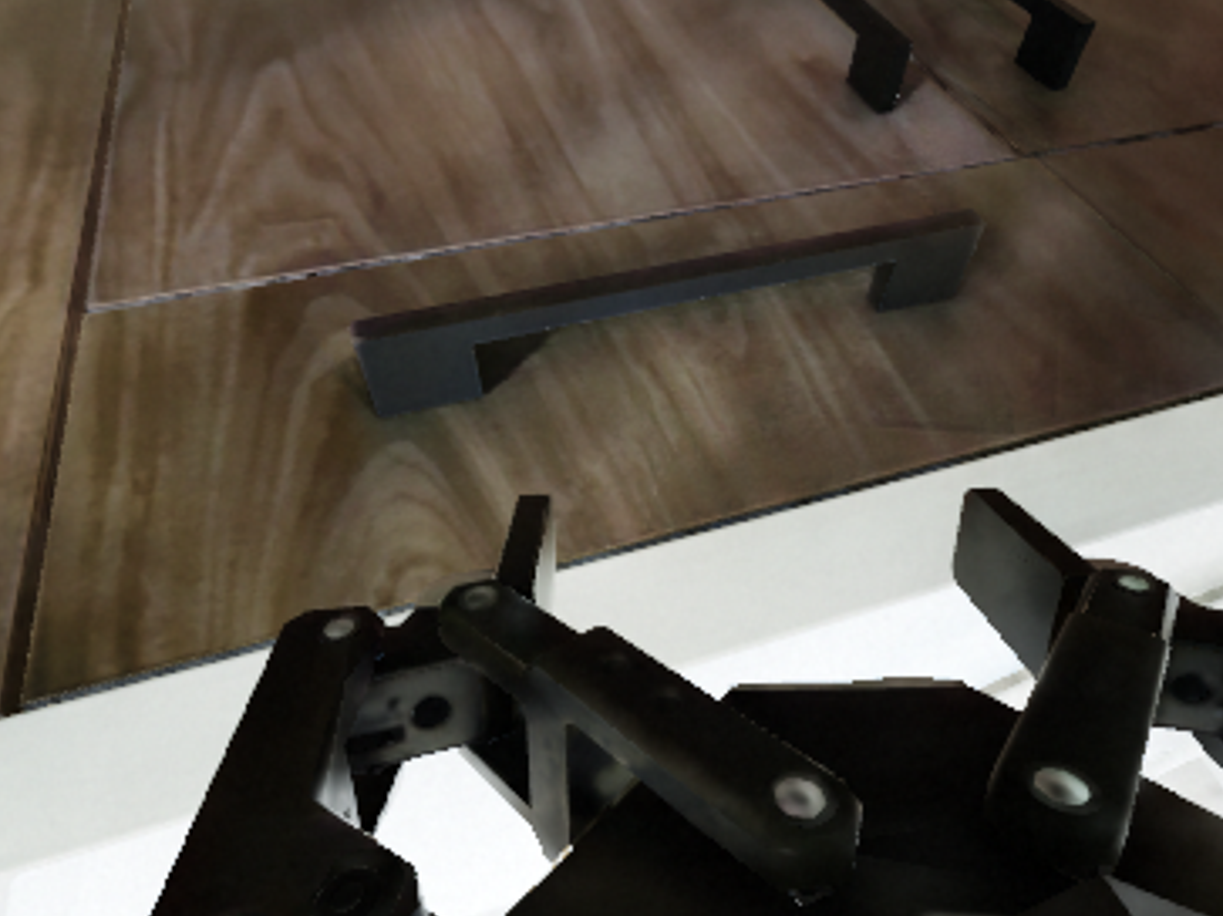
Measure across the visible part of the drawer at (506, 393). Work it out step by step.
Physical size ≈ 40.4 cm
Endpoints: (50, 515), (1117, 231)
Apparent size = √((1117 - 50)² + (515 - 231)²) = 1104 px
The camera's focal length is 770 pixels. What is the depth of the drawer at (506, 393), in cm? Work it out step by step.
Distance from the camera = focal length · physical size / apparent size = 770 · 40.4 / 1104 = 28.2 cm
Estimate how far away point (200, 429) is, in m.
0.244
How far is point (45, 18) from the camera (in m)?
0.414
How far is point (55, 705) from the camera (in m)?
0.188
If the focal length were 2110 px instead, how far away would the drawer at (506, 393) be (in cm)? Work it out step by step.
Distance from the camera = focal length · physical size / apparent size = 2110 · 40.4 / 1104 = 77.2 cm
